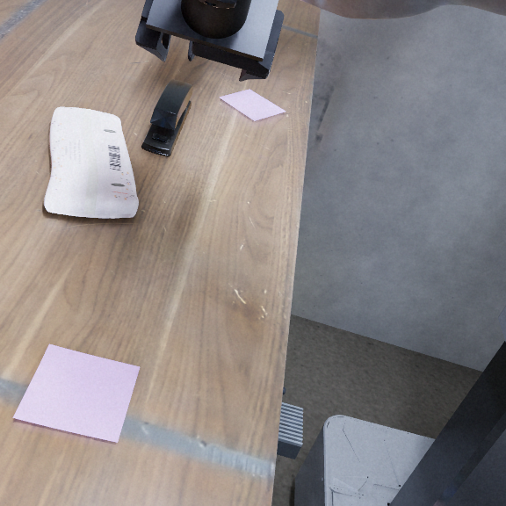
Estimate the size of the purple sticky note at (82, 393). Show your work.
Real size ≈ 7.6 cm
Endpoints: (31, 381), (128, 405)
Apparent size = √((128 − 31)² + (405 − 381)²) = 100 px
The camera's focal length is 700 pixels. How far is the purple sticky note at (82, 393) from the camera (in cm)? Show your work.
Depth = focal length × real size / apparent size = 700 × 7.6 / 100 = 53.2 cm
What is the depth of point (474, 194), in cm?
177.3
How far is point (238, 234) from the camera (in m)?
0.771
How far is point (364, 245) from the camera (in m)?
1.903
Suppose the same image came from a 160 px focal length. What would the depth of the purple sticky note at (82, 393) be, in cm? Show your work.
Depth = focal length × real size / apparent size = 160 × 7.6 / 100 = 12.2 cm
